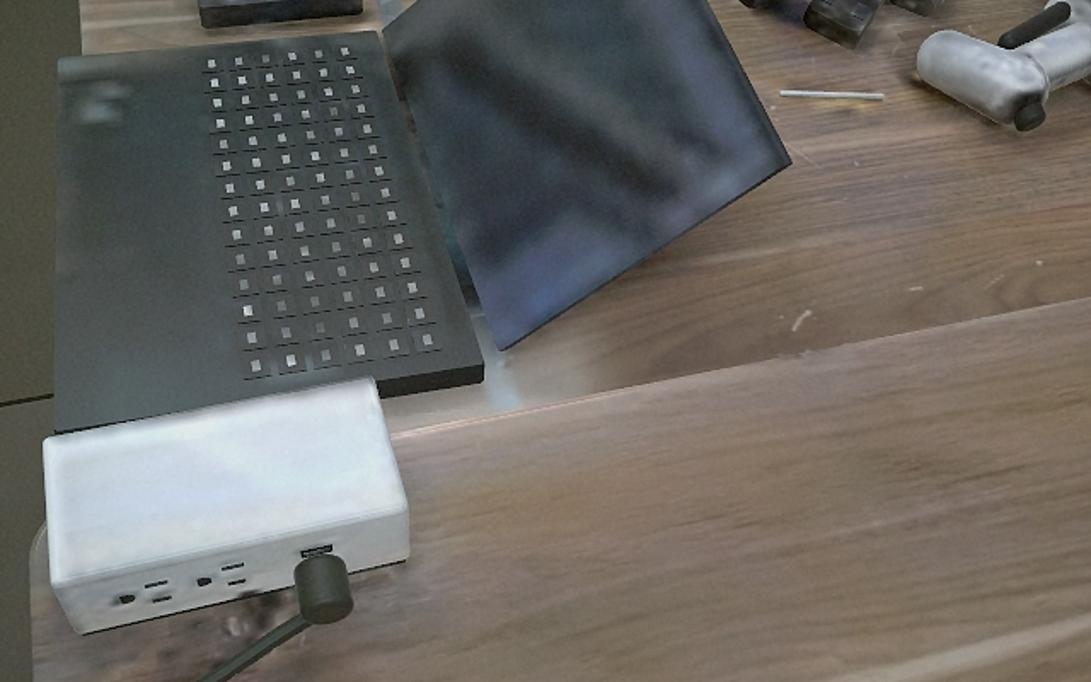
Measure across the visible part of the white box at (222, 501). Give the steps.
Real span ≈ 13.9 cm
Endpoints: (47, 540), (396, 463)
Span in the image = √((396 − 47)² + (540 − 463)²) = 357 px
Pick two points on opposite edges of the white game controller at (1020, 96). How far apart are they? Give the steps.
Real span ≈ 7.2 cm
Endpoints: (1003, 34), (1030, 131)
Span in the image = √((1030 − 1003)² + (131 − 34)²) = 101 px
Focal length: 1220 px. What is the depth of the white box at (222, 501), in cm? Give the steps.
Depth = focal length × real span ÷ span in the image = 1220 × 13.9 ÷ 357 = 47.5 cm
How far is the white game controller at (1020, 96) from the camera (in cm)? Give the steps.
Depth = focal length × real span ÷ span in the image = 1220 × 7.2 ÷ 101 = 87.0 cm
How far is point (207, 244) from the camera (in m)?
0.707
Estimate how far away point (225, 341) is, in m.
0.665
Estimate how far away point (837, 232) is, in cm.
78.1
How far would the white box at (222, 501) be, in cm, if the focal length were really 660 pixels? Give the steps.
Depth = focal length × real span ÷ span in the image = 660 × 13.9 ÷ 357 = 25.7 cm
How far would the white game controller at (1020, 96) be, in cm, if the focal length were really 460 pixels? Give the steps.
Depth = focal length × real span ÷ span in the image = 460 × 7.2 ÷ 101 = 32.8 cm
